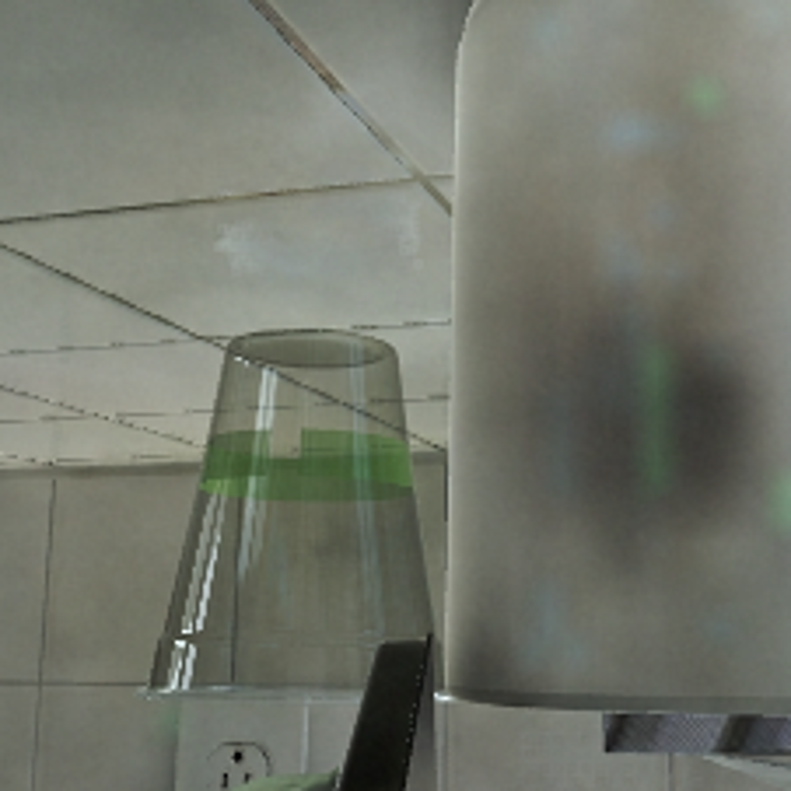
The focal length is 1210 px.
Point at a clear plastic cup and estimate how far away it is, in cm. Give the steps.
Pixel: (313, 523)
Endpoints: (294, 329), (294, 706)
Size in the image = 706 - 329 = 377 px
Actual size ≈ 11.0 cm
Depth = focal length × actual size / size in the image = 1210 × 11.0 / 377 = 35.3 cm
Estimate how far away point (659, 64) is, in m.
0.143
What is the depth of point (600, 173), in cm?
14.4
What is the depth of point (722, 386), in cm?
13.4
